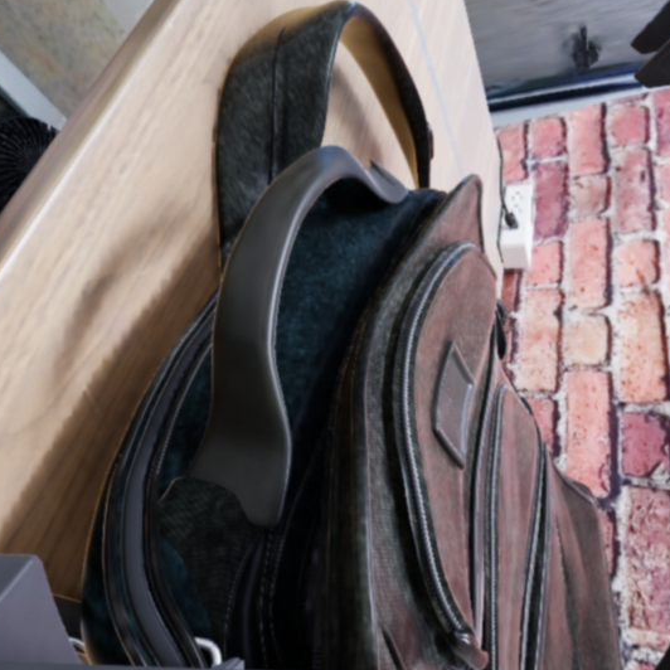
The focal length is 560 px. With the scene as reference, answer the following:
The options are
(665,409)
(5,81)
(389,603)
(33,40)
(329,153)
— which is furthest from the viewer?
(33,40)

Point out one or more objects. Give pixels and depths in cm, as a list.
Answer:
- white power outlet box (516, 252): 95.4 cm

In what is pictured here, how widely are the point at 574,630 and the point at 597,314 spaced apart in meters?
0.589

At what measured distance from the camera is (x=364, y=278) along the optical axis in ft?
0.828

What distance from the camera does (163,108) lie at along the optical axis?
0.849 feet

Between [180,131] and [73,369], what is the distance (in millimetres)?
126

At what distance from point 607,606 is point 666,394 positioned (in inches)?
16.65

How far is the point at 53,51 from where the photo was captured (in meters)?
1.153

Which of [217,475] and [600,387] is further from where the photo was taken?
[600,387]

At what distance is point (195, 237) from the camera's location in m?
0.281

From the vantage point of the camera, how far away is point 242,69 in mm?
291

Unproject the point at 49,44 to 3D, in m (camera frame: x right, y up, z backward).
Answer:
(-0.600, 0.612, -1.145)

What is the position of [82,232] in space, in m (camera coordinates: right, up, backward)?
(-0.101, 0.041, -0.221)

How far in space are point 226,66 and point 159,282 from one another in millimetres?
131

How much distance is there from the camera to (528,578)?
360 millimetres

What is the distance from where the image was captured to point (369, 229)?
10.54 inches

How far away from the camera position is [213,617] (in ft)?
0.526

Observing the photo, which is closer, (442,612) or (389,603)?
(389,603)
